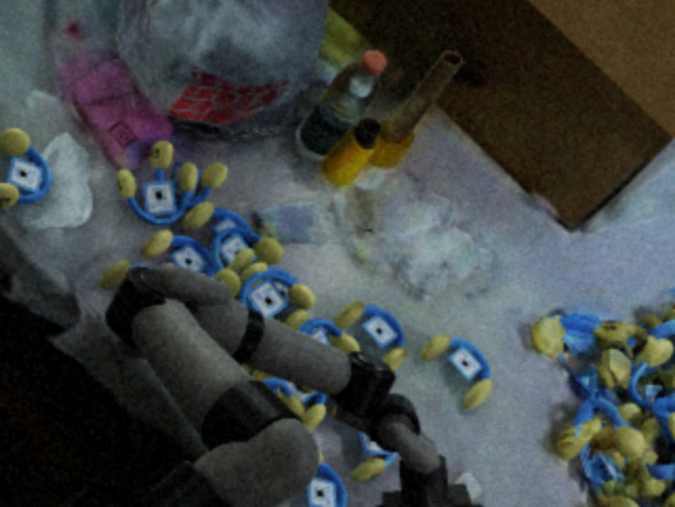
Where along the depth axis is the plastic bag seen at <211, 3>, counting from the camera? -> 236 centimetres
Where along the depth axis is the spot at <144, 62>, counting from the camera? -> 245 centimetres
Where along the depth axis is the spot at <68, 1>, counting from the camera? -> 260 centimetres
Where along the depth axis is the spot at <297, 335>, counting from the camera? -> 208 centimetres
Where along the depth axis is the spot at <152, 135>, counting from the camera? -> 251 centimetres
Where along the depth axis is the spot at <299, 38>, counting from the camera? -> 242 centimetres
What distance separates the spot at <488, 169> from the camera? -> 275 centimetres
